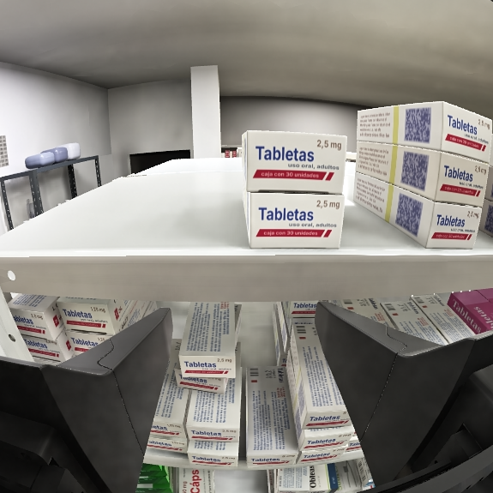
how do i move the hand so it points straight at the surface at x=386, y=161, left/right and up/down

Right: 101 mm, then up: 70 mm

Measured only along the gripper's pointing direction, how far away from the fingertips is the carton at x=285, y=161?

Approximately 17 mm

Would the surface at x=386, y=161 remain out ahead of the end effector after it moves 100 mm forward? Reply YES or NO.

NO

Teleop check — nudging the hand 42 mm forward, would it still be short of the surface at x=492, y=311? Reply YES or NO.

YES

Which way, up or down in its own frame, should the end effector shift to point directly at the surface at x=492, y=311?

Down

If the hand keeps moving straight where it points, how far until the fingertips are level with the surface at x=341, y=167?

Approximately 16 mm

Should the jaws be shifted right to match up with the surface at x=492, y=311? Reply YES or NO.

YES

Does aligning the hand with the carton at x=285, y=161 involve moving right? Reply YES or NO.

YES

